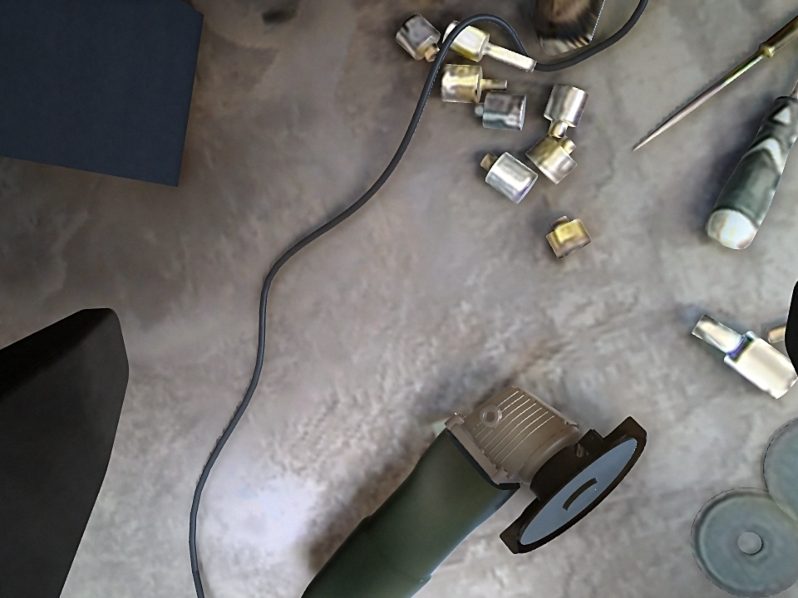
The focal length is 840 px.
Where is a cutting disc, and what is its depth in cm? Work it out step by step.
Position in the image: (775, 549)
Edges: (704, 505), (793, 584)
Span in pixels = √((793 - 704)² + (584 - 505)²) = 119 px
True span ≈ 8.0 cm
Distance from the camera = focal length × true span / span in pixels = 840 × 8.0 / 119 = 56.5 cm
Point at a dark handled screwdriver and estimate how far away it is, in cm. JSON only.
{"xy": [768, 159], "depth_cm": 56.2}
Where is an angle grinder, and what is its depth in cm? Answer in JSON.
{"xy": [514, 441], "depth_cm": 57.6}
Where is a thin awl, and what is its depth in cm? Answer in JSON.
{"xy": [767, 47], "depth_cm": 57.3}
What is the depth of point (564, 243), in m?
0.60
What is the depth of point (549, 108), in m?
0.60
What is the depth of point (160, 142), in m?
0.65
